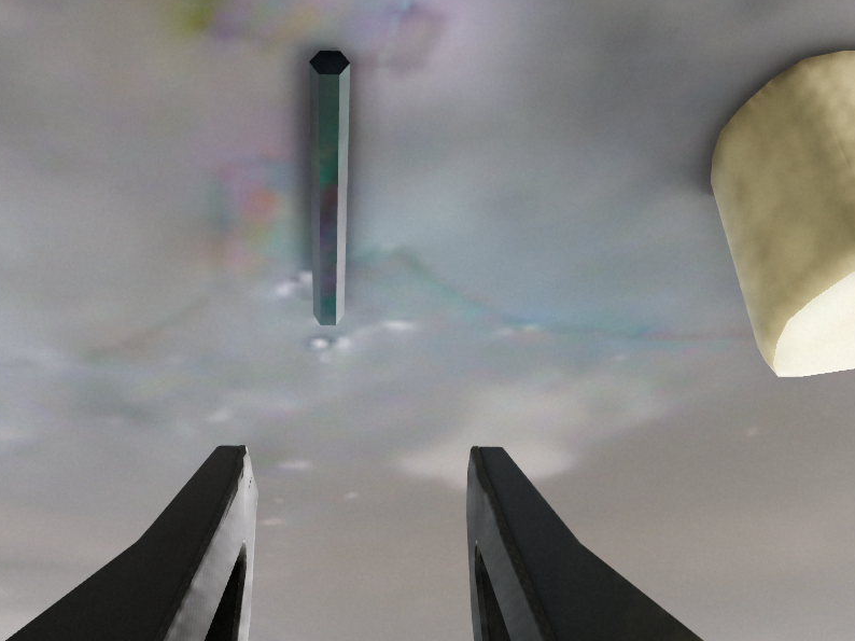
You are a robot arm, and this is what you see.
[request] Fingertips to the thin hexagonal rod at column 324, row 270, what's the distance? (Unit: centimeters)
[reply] 9.3
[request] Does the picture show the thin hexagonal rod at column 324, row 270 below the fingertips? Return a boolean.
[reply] False
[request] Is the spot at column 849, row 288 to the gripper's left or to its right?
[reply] right
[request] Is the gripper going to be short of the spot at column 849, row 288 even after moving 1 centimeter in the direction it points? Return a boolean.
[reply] True
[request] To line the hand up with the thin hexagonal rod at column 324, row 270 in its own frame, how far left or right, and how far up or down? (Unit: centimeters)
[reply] left by 1.0, down by 1.8
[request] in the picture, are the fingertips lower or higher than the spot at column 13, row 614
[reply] Higher
